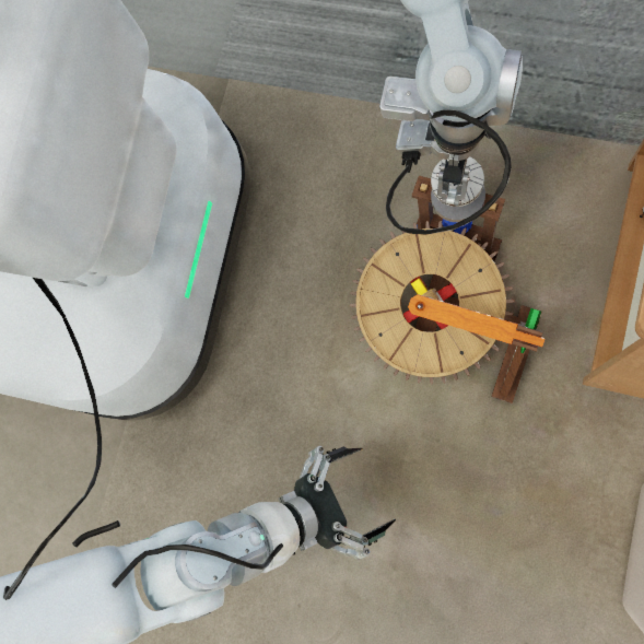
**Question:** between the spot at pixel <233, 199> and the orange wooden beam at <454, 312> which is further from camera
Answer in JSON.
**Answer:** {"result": "spot at pixel <233, 199>"}

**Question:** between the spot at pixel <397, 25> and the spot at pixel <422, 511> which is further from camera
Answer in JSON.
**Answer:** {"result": "spot at pixel <397, 25>"}

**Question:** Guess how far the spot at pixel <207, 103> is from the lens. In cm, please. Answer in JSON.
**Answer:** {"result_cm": 122}

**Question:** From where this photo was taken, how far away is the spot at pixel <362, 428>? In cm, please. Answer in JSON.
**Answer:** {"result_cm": 131}

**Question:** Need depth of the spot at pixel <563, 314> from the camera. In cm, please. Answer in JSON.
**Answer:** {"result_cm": 129}

